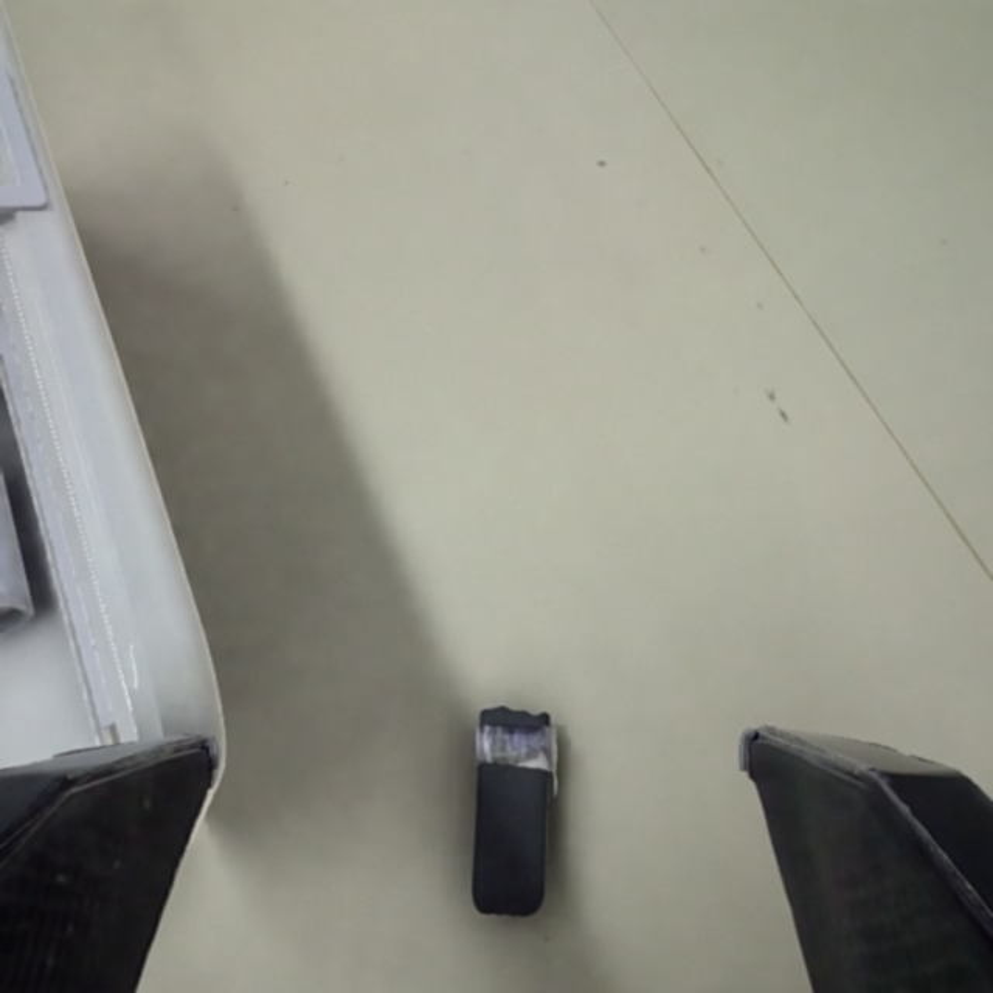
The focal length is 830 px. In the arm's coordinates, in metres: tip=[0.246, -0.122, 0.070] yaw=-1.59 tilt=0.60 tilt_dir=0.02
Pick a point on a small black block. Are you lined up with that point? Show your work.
Small black block: at (501, 779)
Going straight down, the gripper lands at: (498, 783)
Error right in the picture ~ 0.001 m
Error up in the picture ~ 0.001 m
Picture right, in the arm's axes = (cos(yaw), sin(yaw)) = (cos(-1.59), sin(-1.59)) = (-0.019, -1.000)
Picture up, in the arm's axes = (-sin(yaw), cos(yaw)) = (1.000, -0.019)
Move = error right * picture right + error up * picture up = 0.001 * (-0.019, -1.000) + 0.001 * (1.000, -0.019) = (0.001, -0.001) m
New position = tip + move = (0.246, -0.122) + (0.001, -0.001) = (0.247, -0.123) m
Distance to move = sqrt(0.001**2 + (-0.001)**2) = 0.001 m
Lined up (within 0.02 m)? 0.001 < 0.02, so yes
